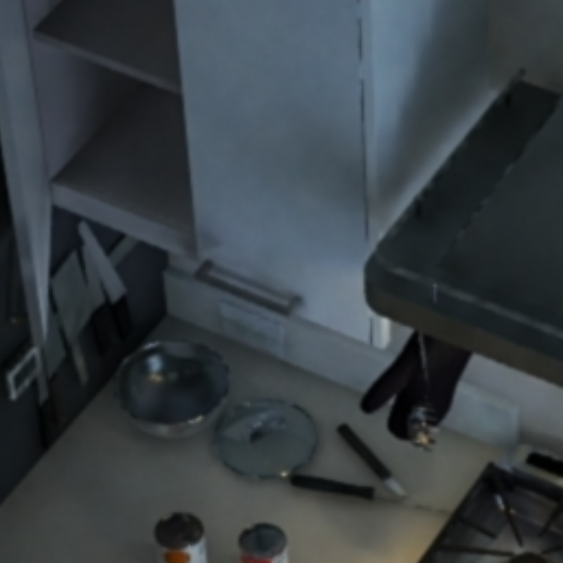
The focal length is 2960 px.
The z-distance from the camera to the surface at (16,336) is 4.7 metres.
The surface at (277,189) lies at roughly 4.3 metres from the camera.
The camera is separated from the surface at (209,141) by 4.3 metres.
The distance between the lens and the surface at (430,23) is 4.1 metres.
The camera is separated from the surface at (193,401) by 5.0 metres.
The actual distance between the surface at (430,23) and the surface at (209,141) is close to 0.4 metres.
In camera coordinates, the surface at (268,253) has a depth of 4.4 metres.
